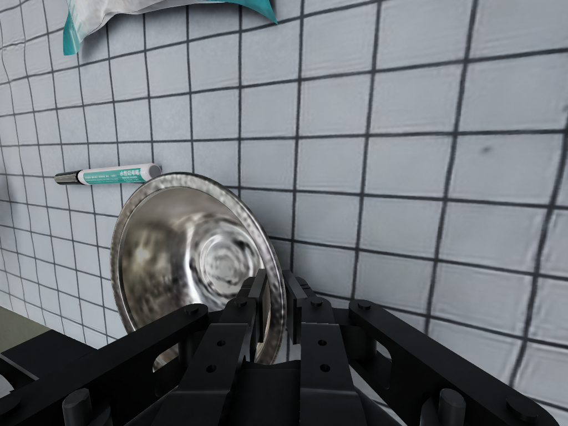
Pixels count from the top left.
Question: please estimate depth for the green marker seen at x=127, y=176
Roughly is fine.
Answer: It's roughly 22 cm from the lens.

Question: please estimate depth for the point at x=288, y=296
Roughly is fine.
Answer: It's roughly 11 cm from the lens.

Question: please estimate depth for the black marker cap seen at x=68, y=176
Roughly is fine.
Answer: It's roughly 25 cm from the lens.

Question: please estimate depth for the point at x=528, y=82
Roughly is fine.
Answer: It's roughly 12 cm from the lens.

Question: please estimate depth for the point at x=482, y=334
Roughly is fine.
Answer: It's roughly 14 cm from the lens.

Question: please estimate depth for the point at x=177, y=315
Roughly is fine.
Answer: It's roughly 9 cm from the lens.

